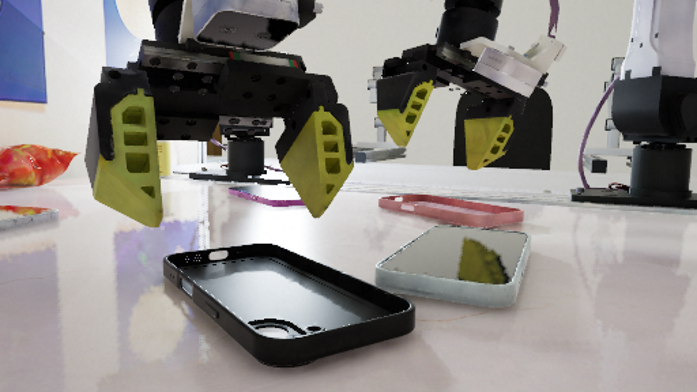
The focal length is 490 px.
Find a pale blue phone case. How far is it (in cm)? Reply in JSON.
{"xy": [388, 279], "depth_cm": 25.6}
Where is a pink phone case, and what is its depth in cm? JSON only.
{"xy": [504, 217], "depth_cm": 45.4}
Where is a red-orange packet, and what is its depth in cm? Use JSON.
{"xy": [37, 161], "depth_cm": 68.7}
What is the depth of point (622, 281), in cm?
28.8
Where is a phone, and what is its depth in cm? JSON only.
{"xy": [440, 255], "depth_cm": 29.7}
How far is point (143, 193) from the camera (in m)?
0.231
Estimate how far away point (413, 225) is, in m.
0.452
